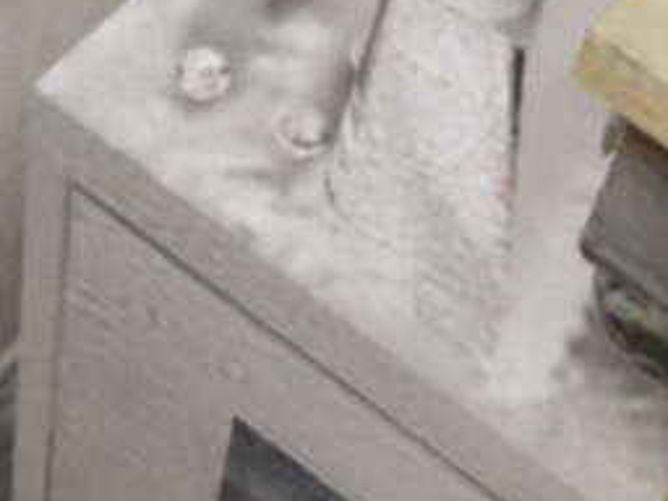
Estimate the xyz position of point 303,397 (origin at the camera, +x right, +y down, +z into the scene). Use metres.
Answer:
(-0.015, 0.074, 1.306)

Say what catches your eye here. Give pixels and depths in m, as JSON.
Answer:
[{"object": "tall white cylinder", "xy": [421, 84], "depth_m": 1.123}]

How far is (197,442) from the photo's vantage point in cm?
141.9

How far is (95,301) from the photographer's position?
1385mm

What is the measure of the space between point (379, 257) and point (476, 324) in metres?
0.06

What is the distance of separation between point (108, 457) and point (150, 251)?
23.6 centimetres

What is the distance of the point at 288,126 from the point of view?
1.25 meters

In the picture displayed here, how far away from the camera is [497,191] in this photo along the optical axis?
114.0 cm

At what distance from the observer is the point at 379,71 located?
1.14 m

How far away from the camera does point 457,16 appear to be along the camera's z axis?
3.559 ft

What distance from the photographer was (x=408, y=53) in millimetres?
1116

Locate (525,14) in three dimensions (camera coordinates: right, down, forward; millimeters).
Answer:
(80, -99, 1094)

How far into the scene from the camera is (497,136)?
112.1 centimetres

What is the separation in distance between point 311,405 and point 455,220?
175mm
